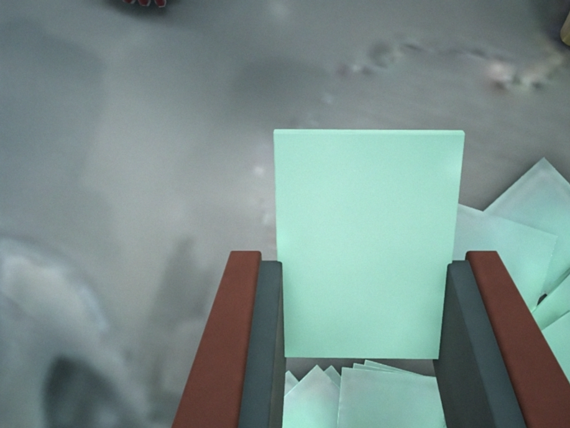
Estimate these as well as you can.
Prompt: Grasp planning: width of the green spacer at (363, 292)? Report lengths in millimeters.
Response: 24

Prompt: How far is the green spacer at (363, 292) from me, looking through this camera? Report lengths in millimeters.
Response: 88

